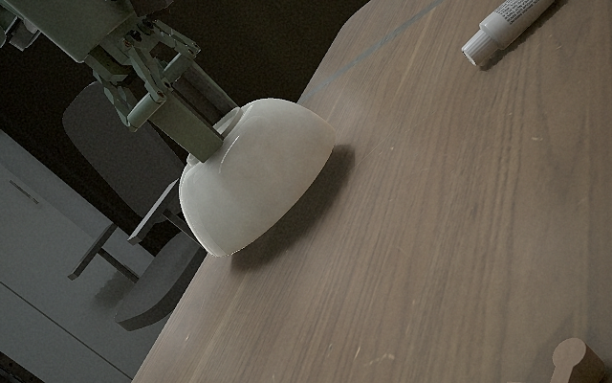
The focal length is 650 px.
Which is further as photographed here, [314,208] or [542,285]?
[314,208]

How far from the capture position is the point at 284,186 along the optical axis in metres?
0.461

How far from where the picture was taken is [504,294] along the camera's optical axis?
261 millimetres

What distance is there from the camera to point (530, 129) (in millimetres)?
337

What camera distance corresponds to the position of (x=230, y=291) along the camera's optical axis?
499mm

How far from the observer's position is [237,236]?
0.473m

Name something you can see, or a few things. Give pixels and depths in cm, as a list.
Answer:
- white toothpaste tube (509, 15): 42.0 cm
- white bowl (278, 168): 46.2 cm

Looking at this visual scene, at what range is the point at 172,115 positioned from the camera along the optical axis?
457 millimetres

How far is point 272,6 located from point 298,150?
1.983m

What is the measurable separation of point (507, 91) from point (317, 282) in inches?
6.31

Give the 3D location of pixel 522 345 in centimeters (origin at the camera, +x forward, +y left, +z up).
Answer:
(23.4, -7.8, -5.5)

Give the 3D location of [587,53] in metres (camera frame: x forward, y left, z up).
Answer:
(0.349, -0.150, 0.074)

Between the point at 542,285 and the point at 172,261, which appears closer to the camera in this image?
the point at 542,285

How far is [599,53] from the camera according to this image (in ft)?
1.114

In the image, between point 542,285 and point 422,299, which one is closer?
point 542,285

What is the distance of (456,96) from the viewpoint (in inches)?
17.32

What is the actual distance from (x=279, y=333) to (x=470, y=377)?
0.164m

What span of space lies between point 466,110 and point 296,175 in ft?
0.413
